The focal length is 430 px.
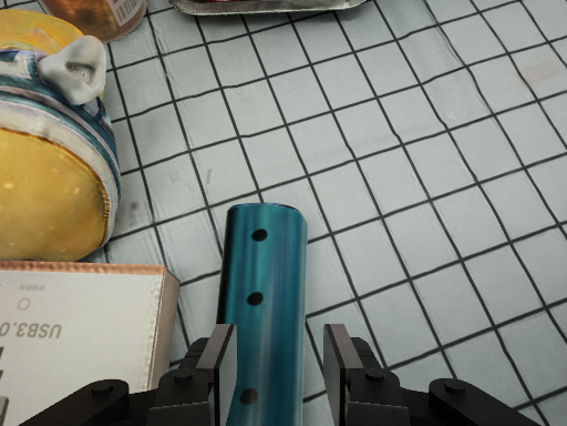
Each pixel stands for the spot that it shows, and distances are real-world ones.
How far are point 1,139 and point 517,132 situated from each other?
1.086 feet

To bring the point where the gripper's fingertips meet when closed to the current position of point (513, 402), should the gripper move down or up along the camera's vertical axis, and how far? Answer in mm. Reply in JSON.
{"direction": "down", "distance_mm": 65}

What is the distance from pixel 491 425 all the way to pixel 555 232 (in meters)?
0.253

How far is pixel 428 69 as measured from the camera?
34.1 cm

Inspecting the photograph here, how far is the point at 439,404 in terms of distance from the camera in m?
0.099

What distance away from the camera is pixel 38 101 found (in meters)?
0.216

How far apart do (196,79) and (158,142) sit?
0.203 ft

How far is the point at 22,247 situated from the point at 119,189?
61 millimetres

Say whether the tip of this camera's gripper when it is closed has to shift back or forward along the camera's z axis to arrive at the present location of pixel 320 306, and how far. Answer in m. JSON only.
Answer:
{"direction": "forward", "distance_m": 0.132}

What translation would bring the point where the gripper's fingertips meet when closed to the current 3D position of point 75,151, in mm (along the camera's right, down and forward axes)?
(-104, -81, 69)

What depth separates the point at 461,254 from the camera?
0.945ft

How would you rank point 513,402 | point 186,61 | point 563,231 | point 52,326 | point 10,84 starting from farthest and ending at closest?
point 186,61 → point 563,231 → point 513,402 → point 52,326 → point 10,84

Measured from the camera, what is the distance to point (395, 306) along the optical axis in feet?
0.916

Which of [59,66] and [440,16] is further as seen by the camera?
[440,16]

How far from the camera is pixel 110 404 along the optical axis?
9.6 cm

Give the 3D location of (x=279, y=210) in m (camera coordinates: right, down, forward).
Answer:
(-0.002, -0.002, 0.253)

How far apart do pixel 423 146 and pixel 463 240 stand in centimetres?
7.5

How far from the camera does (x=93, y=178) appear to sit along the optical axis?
233mm

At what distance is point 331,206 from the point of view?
11.90 inches

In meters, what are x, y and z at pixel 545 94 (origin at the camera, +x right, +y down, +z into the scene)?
(0.203, -0.091, 0.330)

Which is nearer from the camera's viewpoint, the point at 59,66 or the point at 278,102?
the point at 59,66

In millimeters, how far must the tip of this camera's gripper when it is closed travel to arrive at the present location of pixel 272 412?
86

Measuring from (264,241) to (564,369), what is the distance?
20.2 centimetres

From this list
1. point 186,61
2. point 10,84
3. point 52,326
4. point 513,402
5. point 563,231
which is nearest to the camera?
point 10,84

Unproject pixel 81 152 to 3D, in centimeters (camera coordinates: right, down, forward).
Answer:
(-10.4, -3.1, 22.0)

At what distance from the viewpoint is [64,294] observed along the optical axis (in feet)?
0.787
